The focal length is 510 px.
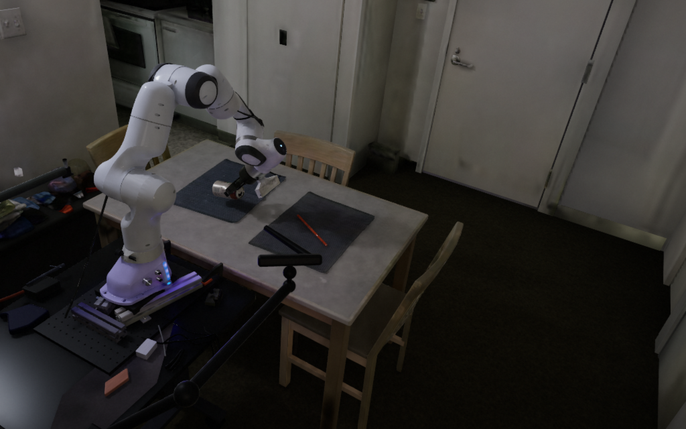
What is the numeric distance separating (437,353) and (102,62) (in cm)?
240.5

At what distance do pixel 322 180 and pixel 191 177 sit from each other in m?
0.587

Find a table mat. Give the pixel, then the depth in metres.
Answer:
(331, 221), 2.094 metres

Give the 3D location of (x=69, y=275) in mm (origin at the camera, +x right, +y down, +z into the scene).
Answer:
(-919, 204, 1725)

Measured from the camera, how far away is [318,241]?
1.972m

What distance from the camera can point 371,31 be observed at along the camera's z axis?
3407mm

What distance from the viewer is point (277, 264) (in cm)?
138.3

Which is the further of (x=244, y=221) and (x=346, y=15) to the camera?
(x=346, y=15)

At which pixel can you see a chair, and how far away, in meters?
(396, 307), 2.148 meters

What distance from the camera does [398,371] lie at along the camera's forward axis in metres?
2.437

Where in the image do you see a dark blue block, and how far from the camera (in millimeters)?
(19,325), 1498 millimeters

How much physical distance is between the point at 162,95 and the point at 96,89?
178.6cm

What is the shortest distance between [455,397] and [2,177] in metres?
2.468

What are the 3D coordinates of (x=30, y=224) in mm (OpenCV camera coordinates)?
(-1432, 45, 2354)

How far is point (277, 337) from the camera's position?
2544 millimetres

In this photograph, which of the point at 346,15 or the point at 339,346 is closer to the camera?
the point at 339,346

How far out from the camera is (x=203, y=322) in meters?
1.606

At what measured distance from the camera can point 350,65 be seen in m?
3.384

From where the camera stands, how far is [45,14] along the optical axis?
2.507 meters

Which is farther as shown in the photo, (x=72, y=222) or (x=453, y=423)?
(x=72, y=222)
